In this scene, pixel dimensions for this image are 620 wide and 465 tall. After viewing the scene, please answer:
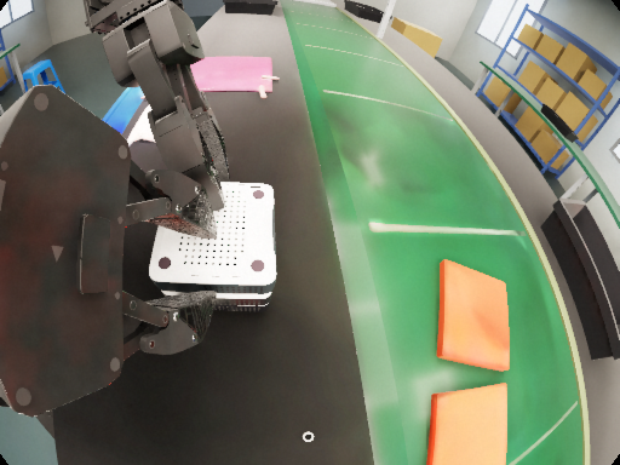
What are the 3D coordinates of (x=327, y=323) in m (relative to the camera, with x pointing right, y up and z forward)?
(0.019, -0.097, 0.266)

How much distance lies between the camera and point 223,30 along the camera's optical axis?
29.48 inches

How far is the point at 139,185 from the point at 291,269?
210 millimetres

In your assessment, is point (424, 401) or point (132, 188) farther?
point (424, 401)

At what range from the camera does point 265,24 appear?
863 millimetres

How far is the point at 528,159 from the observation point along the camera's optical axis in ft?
2.24

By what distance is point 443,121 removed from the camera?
619 millimetres

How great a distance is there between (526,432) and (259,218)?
1.560 ft

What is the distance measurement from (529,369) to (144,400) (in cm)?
51.5

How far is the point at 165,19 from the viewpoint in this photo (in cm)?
11.1

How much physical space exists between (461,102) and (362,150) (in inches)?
26.26

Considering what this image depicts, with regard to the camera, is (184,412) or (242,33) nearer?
(184,412)

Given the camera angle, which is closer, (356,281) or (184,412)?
(184,412)

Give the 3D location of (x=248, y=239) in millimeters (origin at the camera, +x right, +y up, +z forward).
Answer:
(-49, -5, 205)

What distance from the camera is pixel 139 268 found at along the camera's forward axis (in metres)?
0.25

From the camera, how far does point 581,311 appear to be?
1.113 ft

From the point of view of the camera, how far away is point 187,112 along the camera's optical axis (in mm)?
152
